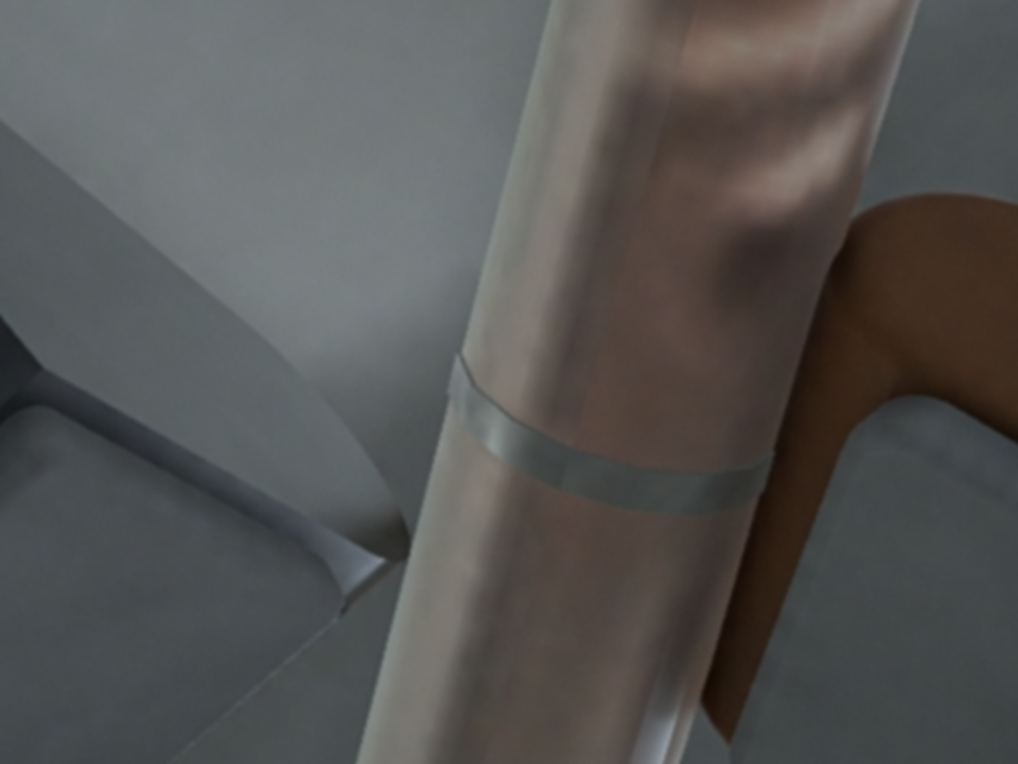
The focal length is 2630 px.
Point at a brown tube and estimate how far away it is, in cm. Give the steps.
Position in the image: (624, 528)
Endpoints: (510, 162), (831, 261)
Span in pixels = sqrt((831 - 510)^2 + (261 - 162)^2) = 336 px
Physical span: about 1.4 cm
Depth = focal length * physical span / span in pixels = 2630 * 1.4 / 336 = 11.0 cm
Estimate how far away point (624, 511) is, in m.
0.11
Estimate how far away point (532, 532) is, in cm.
11.3
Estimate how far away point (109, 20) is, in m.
0.17
